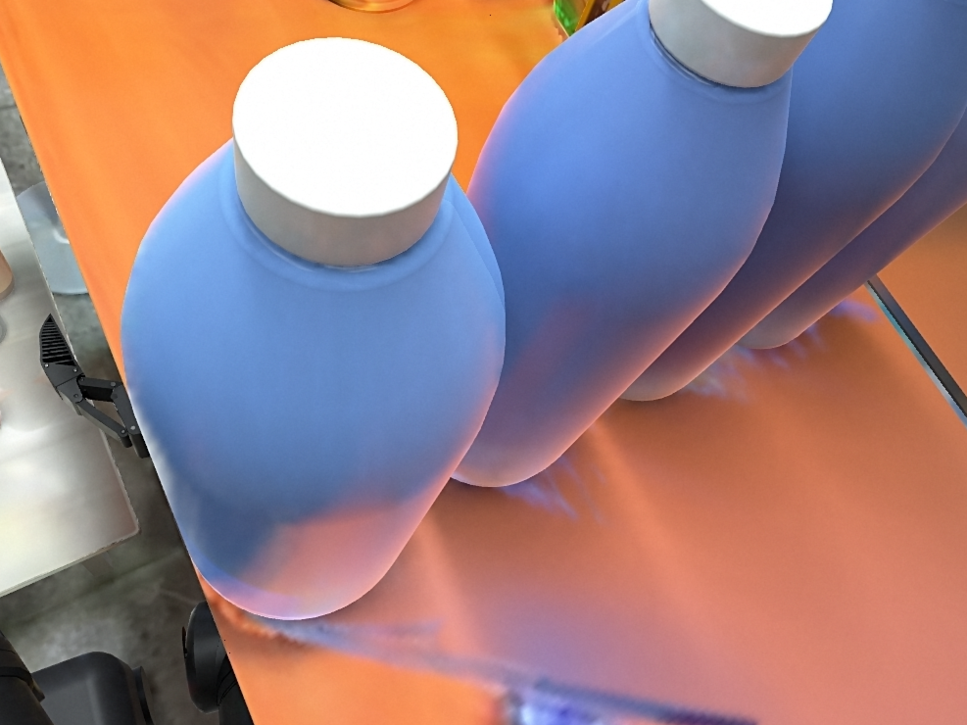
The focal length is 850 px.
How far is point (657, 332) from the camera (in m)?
0.257
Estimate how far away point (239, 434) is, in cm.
17.2
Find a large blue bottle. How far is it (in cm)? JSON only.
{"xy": [658, 106], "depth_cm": 20.0}
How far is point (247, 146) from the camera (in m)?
0.136
